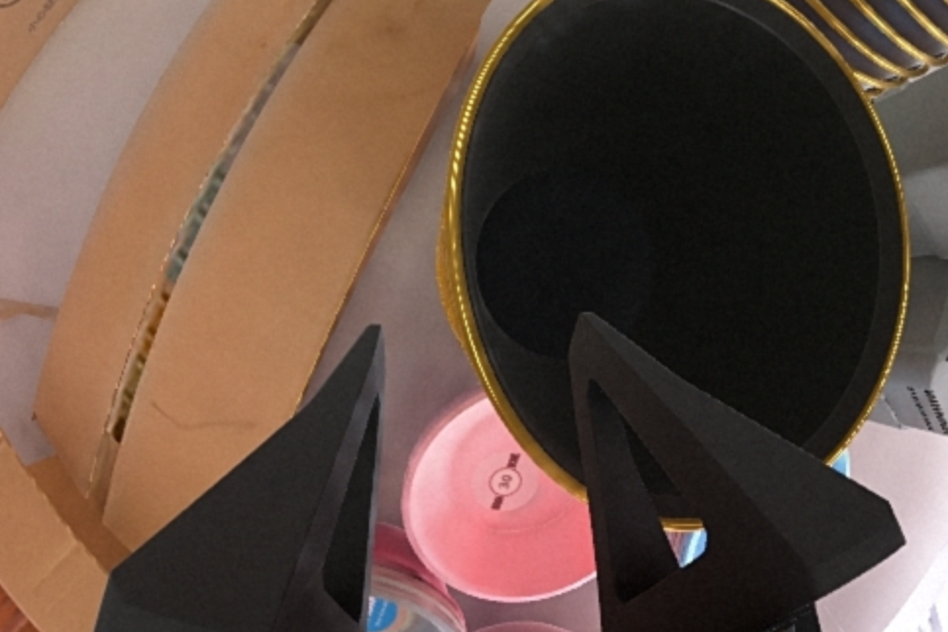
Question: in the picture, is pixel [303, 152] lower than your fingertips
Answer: no

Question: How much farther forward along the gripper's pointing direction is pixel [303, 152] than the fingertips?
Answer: roughly 15 in

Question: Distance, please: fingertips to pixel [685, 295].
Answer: roughly 12 in

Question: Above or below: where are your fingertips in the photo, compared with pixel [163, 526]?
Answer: above

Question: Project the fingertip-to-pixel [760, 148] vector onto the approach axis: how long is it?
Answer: roughly 6 in

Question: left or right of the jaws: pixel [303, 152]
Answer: left

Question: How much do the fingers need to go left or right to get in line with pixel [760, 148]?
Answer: right by 8 in

